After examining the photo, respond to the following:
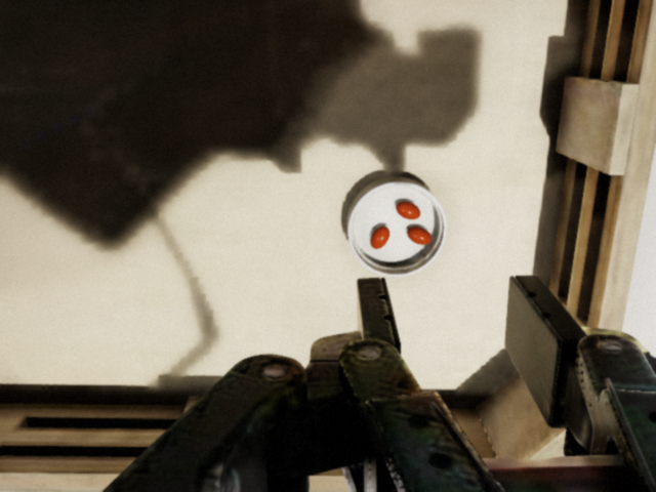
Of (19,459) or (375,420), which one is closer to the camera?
(375,420)

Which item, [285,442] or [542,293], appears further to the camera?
[542,293]

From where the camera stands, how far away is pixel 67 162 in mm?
258

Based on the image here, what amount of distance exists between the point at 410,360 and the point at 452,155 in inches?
3.67

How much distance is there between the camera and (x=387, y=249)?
27.0 centimetres

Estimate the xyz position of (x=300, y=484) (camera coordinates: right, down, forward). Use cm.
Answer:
(-0.5, 4.5, 12.1)

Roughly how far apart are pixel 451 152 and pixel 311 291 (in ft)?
0.272

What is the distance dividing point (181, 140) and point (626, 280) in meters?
0.175

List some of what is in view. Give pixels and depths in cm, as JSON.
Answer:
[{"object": "softgel", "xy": [380, 232], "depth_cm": 26.1}]

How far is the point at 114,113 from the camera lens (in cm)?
25.2

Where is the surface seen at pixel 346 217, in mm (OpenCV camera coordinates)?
(8, -12, 267)

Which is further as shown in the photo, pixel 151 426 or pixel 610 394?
pixel 151 426

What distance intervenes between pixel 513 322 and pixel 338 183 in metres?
0.117

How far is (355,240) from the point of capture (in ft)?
0.865

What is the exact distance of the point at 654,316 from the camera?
287mm

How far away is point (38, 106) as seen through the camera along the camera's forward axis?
0.251m

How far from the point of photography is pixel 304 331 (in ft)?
0.926

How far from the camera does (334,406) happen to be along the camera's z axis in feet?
0.386
